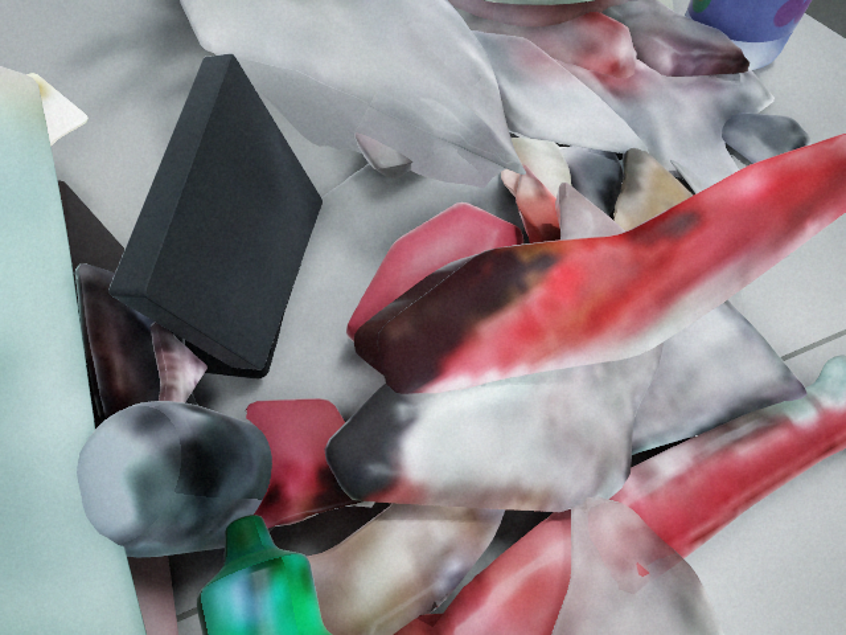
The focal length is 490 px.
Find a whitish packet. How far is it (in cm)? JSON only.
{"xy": [493, 437], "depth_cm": 14.9}
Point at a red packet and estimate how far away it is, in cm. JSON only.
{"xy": [662, 255], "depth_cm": 14.8}
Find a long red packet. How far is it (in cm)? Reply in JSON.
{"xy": [688, 494], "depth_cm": 16.7}
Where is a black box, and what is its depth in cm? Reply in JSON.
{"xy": [213, 294], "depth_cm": 17.6}
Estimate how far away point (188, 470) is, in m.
0.13
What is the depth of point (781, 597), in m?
0.17
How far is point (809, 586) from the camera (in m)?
0.17
